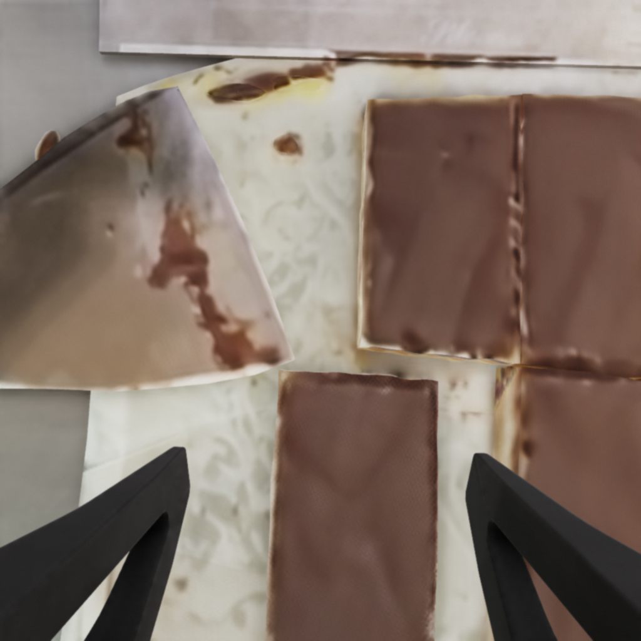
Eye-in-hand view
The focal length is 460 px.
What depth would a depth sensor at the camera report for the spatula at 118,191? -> 7.3 in.
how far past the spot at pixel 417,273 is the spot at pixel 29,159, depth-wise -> Roughly 1.3 in farther from the camera.
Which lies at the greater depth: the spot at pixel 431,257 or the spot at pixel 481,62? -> The farther one is the spot at pixel 481,62.
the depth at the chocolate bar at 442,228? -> Looks like 6.4 in.
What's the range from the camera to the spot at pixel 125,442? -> The spot at pixel 125,442 sits about 7.0 in away.
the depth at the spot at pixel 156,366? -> Depth: 7.0 in.
